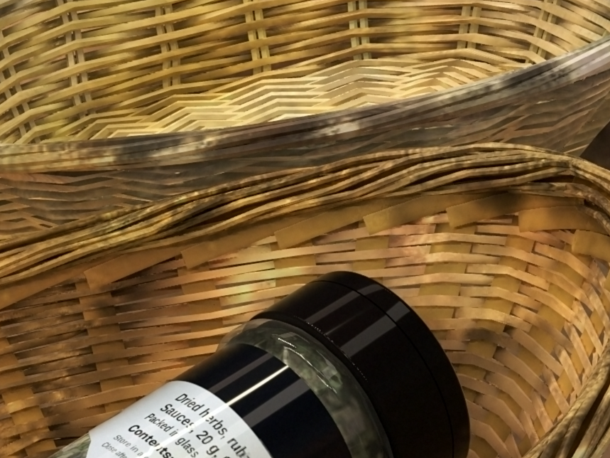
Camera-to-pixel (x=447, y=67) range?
27 in
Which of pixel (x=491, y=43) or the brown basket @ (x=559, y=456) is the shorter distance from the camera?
The brown basket @ (x=559, y=456)
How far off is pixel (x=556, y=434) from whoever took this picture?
17 in
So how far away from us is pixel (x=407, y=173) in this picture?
20 in
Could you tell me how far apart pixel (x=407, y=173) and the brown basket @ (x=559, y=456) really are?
4 in
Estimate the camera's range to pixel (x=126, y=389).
20 in
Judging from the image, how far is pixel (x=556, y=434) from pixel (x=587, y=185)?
3 in
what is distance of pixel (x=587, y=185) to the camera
20 in
